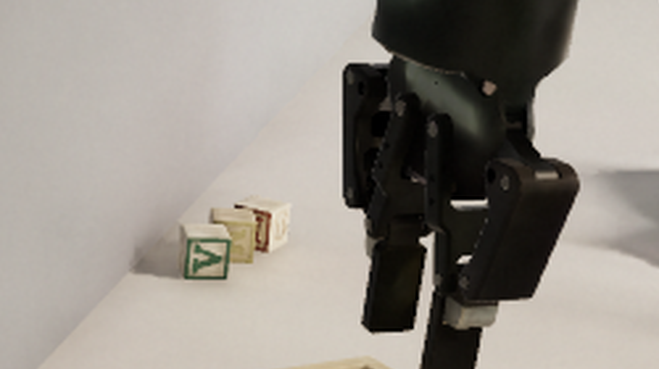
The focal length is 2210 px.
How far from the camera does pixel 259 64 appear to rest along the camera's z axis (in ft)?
5.86

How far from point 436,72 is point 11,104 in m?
0.39

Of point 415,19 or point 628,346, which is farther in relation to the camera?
point 628,346

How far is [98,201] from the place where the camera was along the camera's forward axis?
1365 mm

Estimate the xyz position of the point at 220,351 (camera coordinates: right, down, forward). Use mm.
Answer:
(-67, 102, 1345)

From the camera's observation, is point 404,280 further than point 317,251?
No

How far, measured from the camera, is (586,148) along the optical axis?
188.5 cm

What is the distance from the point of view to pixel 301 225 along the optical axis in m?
1.60

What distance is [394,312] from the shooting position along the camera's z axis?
2.936 feet

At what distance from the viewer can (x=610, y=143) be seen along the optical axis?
191.0 centimetres

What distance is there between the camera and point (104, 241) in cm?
139.2

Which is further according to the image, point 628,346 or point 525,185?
point 628,346

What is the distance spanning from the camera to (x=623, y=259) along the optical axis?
1603 millimetres

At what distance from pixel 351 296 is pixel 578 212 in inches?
11.88

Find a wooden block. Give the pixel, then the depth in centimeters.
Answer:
(196, 241), 145.6 centimeters

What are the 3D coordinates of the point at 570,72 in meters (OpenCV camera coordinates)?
(0.233, -0.108, 2.150)

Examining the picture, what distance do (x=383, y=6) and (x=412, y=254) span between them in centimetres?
11.7

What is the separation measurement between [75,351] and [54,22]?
0.22m
